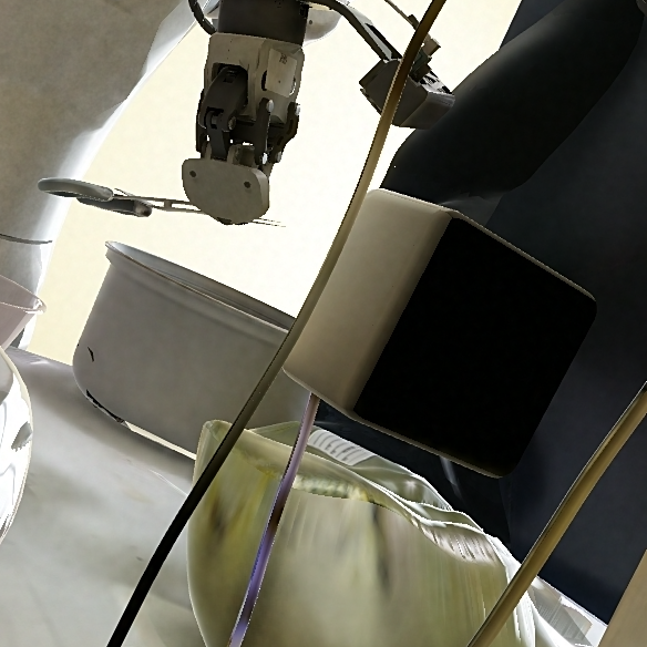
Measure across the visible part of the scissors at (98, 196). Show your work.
Real size ≈ 10.8 cm
Endpoints: (37, 185), (180, 212)
Apparent size = sqrt((180 - 37)^2 + (212 - 185)^2) = 146 px
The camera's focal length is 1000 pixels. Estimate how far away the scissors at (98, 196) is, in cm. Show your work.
Distance = focal length * real size / apparent size = 1000 * 10.8 / 146 = 74.0 cm
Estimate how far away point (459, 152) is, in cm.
114.1
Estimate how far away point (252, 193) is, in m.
0.638
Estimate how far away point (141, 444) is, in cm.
80.2
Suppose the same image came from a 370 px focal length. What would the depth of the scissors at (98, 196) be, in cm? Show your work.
Distance = focal length * real size / apparent size = 370 * 10.8 / 146 = 27.4 cm
